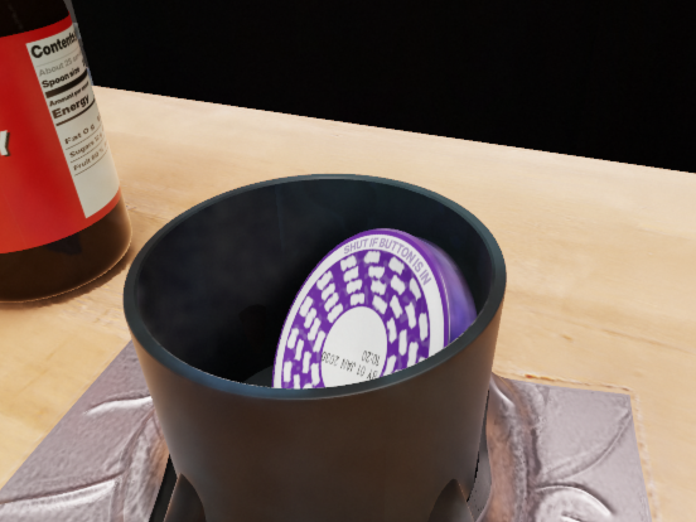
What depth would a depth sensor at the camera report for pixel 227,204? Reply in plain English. I'd estimate 145 millimetres.
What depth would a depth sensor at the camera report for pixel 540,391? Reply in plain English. I'd estimate 173 millimetres.
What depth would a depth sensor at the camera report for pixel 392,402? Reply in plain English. I'd estimate 90 millimetres.
